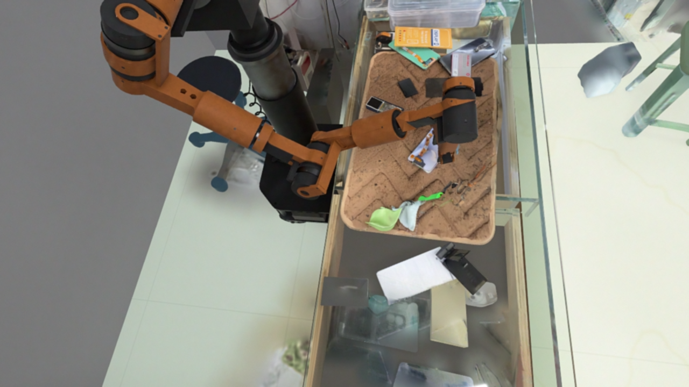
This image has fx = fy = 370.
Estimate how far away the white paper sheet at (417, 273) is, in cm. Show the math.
Actual size ≈ 16.3 cm
Endpoints: (382, 288), (442, 264)
Size in the image = √((442 - 382)² + (288 - 264)²) = 65 px
Depth = focal length × actual size / size in the image = 370 × 16.3 / 65 = 92.8 cm
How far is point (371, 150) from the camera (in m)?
1.08
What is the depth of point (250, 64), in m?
1.04
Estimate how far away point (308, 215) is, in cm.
172.6
